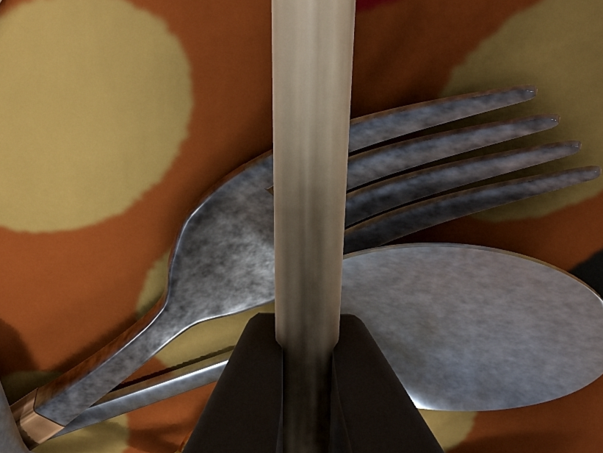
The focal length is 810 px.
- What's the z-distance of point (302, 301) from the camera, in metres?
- 0.071 metres.
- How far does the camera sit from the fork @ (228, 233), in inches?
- 4.8 inches.
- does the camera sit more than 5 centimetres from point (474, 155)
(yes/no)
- Yes.
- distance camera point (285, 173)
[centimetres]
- 6.4 centimetres.
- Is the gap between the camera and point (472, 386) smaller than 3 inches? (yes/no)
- No.
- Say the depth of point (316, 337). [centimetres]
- 7.3 centimetres.
